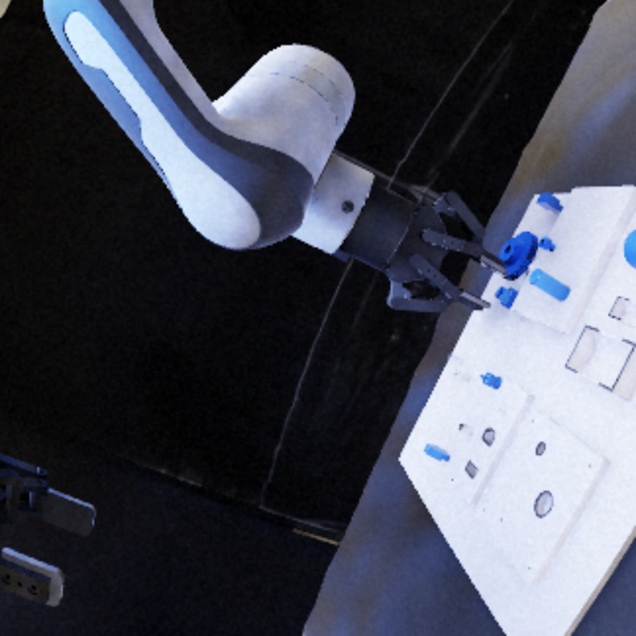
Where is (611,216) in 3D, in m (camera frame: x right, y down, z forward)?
(0.253, -0.099, 0.407)

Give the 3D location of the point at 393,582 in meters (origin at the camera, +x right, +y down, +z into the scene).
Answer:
(0.075, 0.301, 0.541)

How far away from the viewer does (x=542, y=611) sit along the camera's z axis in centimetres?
30.0

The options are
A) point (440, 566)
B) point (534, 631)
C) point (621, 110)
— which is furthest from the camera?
point (621, 110)

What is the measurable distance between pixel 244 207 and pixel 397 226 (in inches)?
7.25

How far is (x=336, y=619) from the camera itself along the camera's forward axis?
25.56 inches

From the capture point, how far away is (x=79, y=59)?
29.6 centimetres

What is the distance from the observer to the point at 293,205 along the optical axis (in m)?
0.351

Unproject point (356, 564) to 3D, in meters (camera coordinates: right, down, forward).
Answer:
(0.040, 0.335, 0.660)

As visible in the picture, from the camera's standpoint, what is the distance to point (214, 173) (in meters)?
0.329

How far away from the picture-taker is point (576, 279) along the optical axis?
41.9 centimetres

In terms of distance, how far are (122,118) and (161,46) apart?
0.056m

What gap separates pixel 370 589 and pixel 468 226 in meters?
0.450

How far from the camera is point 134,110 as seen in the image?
31.1 centimetres

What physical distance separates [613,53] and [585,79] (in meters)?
0.058

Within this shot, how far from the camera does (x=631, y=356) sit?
1.004ft

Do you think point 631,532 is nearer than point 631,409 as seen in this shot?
Yes

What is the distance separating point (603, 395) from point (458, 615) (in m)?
0.239

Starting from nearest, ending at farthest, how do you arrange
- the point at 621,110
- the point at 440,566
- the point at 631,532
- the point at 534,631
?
1. the point at 631,532
2. the point at 534,631
3. the point at 440,566
4. the point at 621,110

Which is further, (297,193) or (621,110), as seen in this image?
(621,110)

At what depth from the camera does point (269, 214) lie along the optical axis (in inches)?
13.67

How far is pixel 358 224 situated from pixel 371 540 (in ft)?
1.359
